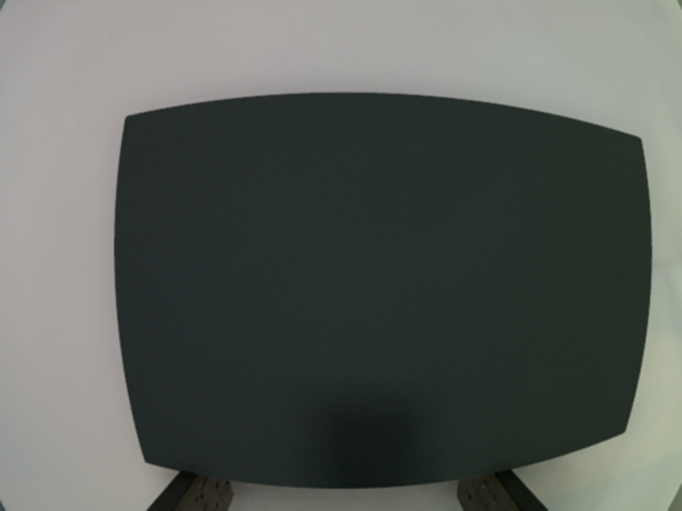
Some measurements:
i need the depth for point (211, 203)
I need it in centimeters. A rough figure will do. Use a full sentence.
Along the camera's viewing axis, point (211, 203) is 7 centimetres out.
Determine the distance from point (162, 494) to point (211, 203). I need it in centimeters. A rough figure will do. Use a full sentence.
The distance from point (162, 494) to point (211, 203) is 8 centimetres.
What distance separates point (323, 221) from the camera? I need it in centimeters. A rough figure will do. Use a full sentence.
Looking through the camera, point (323, 221) is about 7 centimetres away.
